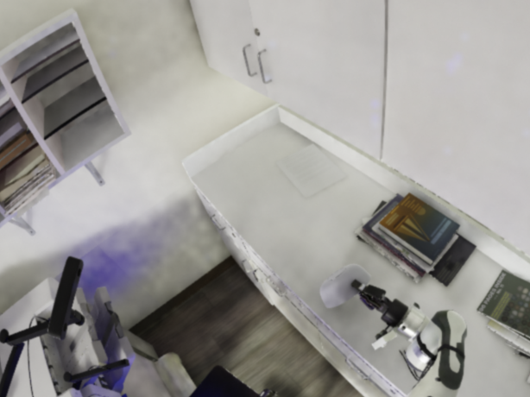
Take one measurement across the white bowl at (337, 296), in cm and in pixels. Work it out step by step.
Actual size ≈ 15.9 cm
Edges: (322, 299), (365, 270)
Size in the image = sqrt((365 - 322)^2 + (299 - 270)^2) = 52 px
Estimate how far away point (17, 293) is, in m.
1.053
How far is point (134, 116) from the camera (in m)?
1.165
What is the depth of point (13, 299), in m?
1.041
